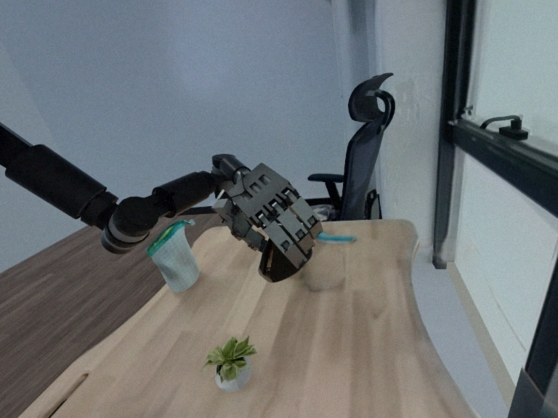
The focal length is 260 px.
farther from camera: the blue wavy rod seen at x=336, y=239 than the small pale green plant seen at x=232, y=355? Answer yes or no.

Yes

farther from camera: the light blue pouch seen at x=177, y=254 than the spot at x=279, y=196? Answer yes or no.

Yes

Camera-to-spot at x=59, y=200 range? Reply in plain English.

Close to 46.4 cm.

